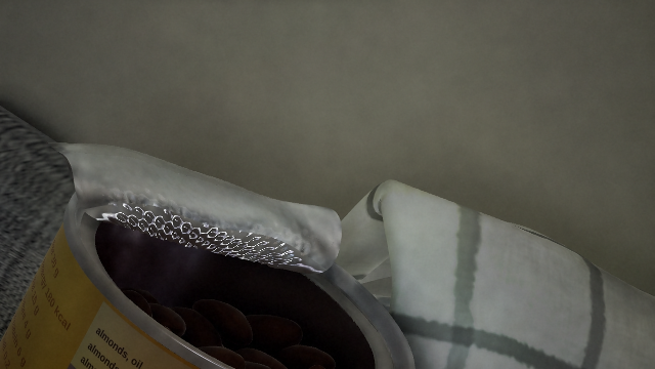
Q: What depth would a depth sensor at the camera report for the dark brown nut at (237, 329)? Say it as you would aloud.
A: five hundred fifty-five millimetres
Q: The dark brown nut at (237, 329) — real length? Say it as you would aloud.
A: fifteen millimetres
